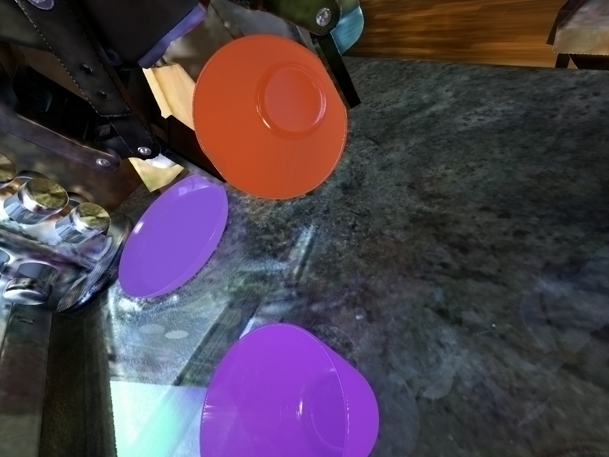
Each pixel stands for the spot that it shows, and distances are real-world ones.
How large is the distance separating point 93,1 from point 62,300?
19.34 inches

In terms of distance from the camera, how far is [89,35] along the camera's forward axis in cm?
7.6

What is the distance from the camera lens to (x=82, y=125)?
0.394 ft

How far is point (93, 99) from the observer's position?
0.296 ft

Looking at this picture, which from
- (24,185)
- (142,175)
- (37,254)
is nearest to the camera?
(24,185)

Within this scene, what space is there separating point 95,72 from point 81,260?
0.42 meters

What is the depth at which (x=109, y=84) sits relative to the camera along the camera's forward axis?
8.7 centimetres

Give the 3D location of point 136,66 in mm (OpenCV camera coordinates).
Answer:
(-57, -55, 92)

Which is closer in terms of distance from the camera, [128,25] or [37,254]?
[128,25]

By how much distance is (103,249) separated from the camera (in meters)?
0.43

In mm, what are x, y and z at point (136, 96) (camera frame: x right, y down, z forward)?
(-64, -50, 103)

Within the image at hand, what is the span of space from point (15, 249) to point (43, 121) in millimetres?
372

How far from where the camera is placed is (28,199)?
12.91 inches

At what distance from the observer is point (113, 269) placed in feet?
1.33

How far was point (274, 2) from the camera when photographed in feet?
0.26

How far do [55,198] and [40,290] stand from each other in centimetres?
12.4

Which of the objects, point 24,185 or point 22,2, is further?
point 24,185
